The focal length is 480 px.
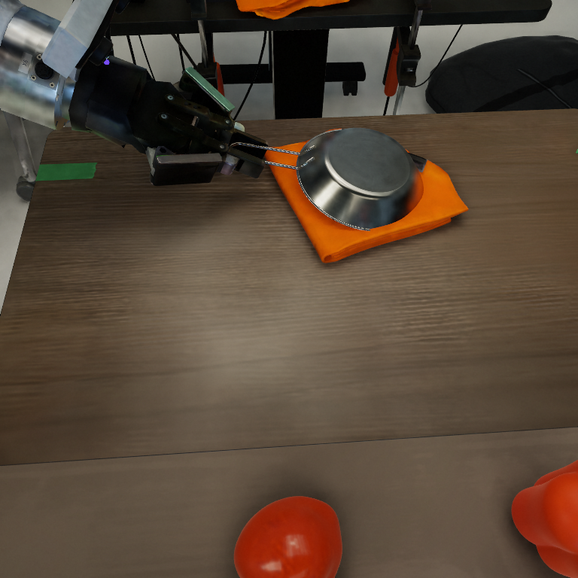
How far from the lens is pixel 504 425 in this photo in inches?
14.82

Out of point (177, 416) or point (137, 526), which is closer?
point (137, 526)

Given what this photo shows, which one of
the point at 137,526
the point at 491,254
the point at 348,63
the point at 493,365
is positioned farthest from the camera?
the point at 348,63

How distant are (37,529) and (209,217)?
319 mm

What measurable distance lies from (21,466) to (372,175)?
0.36 metres

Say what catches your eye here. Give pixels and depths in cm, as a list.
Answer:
- silver pan (380, 187): 44.6 cm
- orange cloth (342, 236): 44.5 cm
- clamp (406, 73): 62.5 cm

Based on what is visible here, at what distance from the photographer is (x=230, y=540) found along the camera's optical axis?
21.7 centimetres

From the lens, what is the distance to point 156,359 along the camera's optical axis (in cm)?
40.0

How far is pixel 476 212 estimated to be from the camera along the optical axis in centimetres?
48.5

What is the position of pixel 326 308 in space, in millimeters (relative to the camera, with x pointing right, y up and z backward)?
(33, -17, -427)

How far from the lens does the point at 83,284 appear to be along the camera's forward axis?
0.44 metres

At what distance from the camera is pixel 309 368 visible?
1.306 ft

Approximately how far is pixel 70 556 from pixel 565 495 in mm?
209

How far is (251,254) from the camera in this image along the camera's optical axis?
45.5 centimetres

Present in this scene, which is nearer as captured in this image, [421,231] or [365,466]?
[365,466]

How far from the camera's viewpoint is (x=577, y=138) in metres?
0.54

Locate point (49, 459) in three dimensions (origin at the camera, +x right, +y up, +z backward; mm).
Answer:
(-181, -129, -359)

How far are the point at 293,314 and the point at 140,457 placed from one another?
0.700ft
